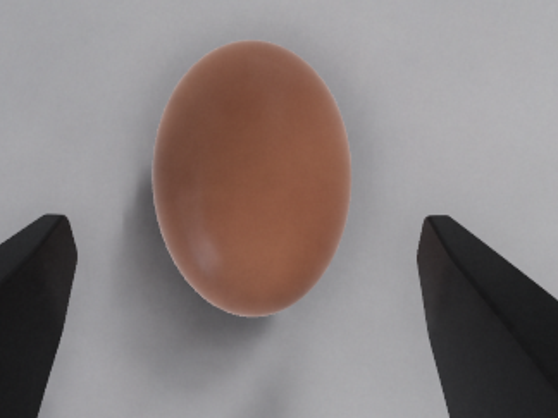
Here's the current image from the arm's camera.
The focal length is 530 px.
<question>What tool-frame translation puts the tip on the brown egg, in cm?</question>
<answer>0.5 cm to the right, 1.9 cm up, 1.2 cm forward.</answer>
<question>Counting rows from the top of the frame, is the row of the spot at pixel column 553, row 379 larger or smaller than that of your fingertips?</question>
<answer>Larger.</answer>
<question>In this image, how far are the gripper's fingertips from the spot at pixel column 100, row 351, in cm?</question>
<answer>6.7 cm.</answer>
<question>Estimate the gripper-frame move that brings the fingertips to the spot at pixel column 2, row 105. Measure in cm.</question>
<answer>6.6 cm to the left, 0.7 cm up, 4.5 cm forward.</answer>
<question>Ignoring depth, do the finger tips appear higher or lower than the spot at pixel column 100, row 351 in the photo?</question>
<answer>Higher.</answer>
